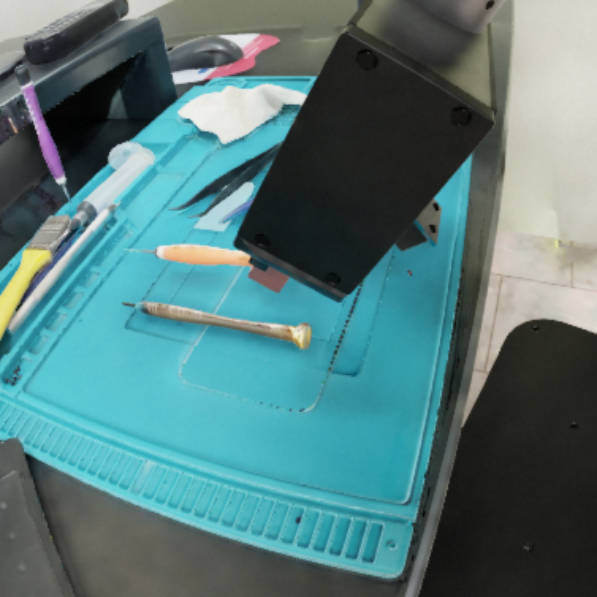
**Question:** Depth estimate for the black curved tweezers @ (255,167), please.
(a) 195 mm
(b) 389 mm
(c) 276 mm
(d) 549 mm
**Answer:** (b) 389 mm

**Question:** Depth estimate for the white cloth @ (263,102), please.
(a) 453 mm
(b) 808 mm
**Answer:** (a) 453 mm

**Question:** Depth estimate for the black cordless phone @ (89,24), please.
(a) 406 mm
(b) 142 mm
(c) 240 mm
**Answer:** (a) 406 mm

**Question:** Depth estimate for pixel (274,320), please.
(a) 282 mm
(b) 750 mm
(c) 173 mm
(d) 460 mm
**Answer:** (a) 282 mm

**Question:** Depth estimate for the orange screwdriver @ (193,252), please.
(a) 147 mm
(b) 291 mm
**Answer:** (b) 291 mm

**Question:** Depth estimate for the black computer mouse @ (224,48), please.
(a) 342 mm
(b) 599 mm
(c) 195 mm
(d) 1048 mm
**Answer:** (b) 599 mm

